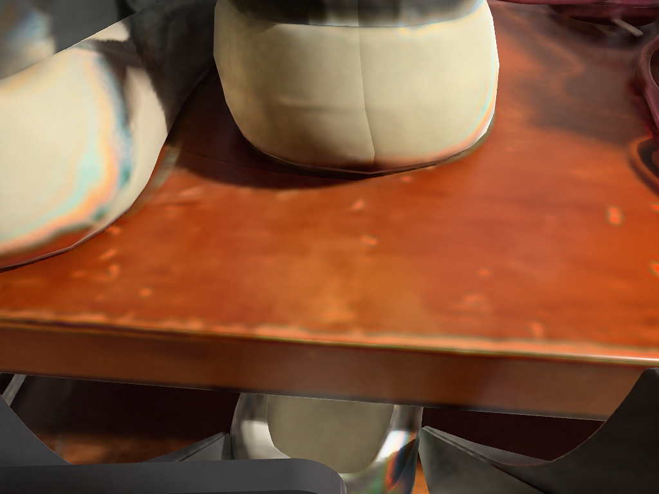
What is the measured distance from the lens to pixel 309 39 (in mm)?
104

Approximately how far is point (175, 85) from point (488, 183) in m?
0.107

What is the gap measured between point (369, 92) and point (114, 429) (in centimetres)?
21.1

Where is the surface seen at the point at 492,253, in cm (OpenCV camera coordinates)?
(4.2, 0.2, 10.9)

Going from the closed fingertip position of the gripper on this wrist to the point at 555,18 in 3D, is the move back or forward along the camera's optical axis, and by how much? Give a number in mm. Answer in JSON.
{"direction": "forward", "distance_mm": 67}

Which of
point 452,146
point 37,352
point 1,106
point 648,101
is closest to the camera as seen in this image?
point 1,106

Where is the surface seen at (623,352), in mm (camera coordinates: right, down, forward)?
(62, 22, 89)

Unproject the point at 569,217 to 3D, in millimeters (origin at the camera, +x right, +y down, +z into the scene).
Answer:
(66, -8, 118)

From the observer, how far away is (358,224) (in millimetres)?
116

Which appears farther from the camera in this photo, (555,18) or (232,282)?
(555,18)

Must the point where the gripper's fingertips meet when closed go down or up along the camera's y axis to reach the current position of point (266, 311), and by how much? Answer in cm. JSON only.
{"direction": "up", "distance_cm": 5.4}

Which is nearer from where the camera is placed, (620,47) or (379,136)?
(379,136)

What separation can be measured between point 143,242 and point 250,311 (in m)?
0.037

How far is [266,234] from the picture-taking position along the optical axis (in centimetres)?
11.3

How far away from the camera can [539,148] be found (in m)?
0.140

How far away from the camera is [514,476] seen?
8.2cm

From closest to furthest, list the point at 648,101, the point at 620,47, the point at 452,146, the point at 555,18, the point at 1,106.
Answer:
the point at 1,106
the point at 452,146
the point at 648,101
the point at 620,47
the point at 555,18

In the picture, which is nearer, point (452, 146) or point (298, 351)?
point (298, 351)

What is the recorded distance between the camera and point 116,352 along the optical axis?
0.103m

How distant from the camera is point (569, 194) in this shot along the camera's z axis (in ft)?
0.408

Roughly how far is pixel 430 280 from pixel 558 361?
0.104 ft

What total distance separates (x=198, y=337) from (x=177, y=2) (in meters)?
0.115

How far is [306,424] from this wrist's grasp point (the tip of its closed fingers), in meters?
0.033

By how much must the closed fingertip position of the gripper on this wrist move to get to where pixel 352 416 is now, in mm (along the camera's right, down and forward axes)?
(13, 5, 34)

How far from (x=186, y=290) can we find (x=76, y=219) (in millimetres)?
32

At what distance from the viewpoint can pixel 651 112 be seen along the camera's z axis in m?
0.152

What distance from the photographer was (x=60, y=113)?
0.094 metres
